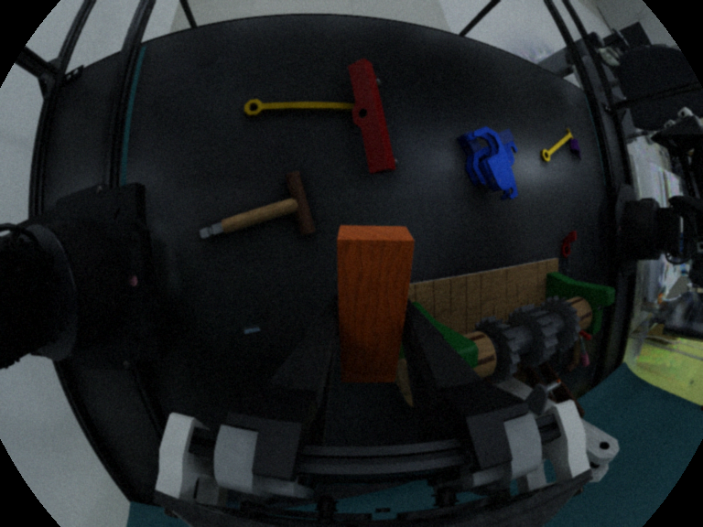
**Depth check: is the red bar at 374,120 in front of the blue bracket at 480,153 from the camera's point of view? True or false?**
true

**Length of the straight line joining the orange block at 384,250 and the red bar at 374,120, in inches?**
7.7 inches

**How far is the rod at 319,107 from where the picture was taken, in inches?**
10.2 inches

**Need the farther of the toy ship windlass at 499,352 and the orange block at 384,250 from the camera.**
the toy ship windlass

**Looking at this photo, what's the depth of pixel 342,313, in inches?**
4.7 inches

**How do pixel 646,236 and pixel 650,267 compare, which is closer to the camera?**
pixel 646,236

